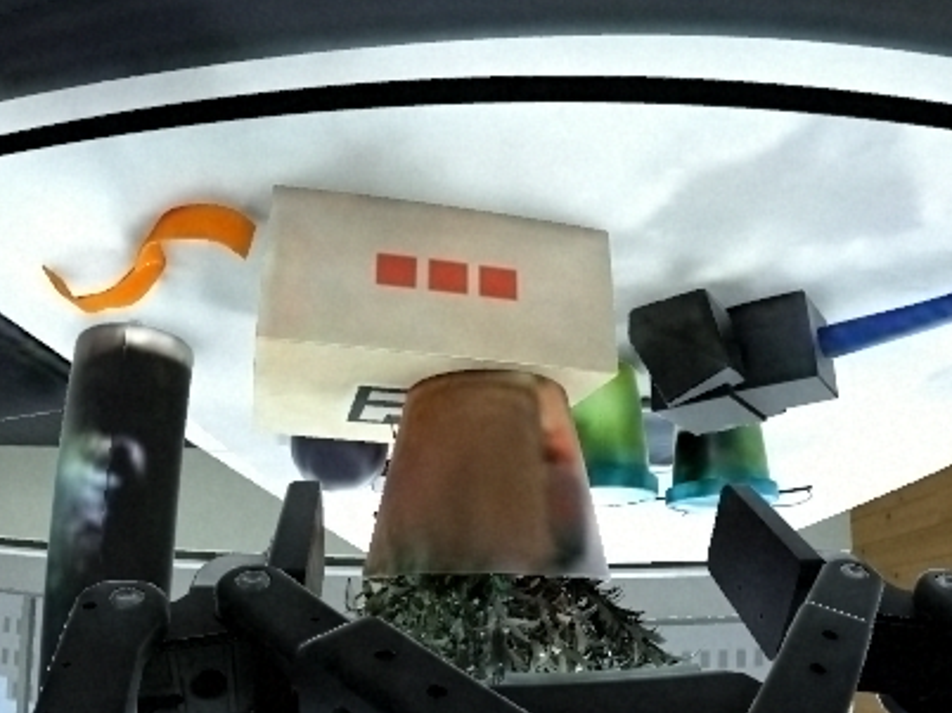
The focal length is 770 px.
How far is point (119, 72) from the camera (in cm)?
16.0
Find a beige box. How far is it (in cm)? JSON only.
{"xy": [548, 290], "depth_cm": 27.9}
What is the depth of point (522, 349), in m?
0.27
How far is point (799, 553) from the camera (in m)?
0.12
